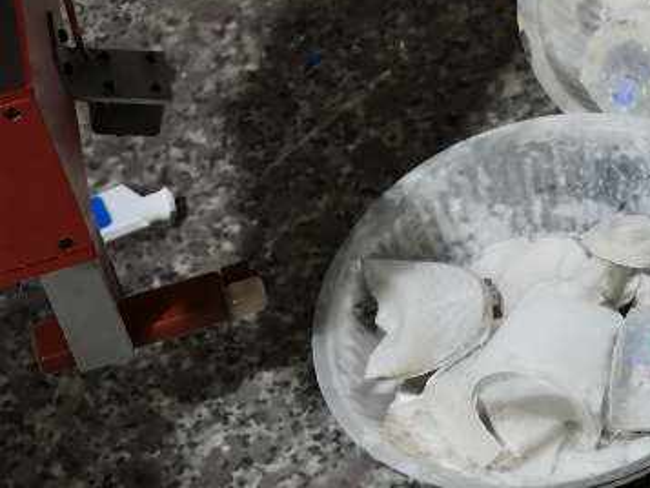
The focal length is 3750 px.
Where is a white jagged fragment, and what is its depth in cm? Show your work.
Position in the image: (454, 308)
Opposite edges: (375, 317), (493, 312)
Size in pixels = sqrt((493 - 375)^2 + (317 - 312)^2) = 118 px
Actual size ≈ 4.3 cm
Distance from the camera = focal length * actual size / size in pixels = 3750 * 4.3 / 118 = 136.7 cm
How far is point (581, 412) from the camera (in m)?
1.32
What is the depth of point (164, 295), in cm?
135.9
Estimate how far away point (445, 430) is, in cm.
133.6
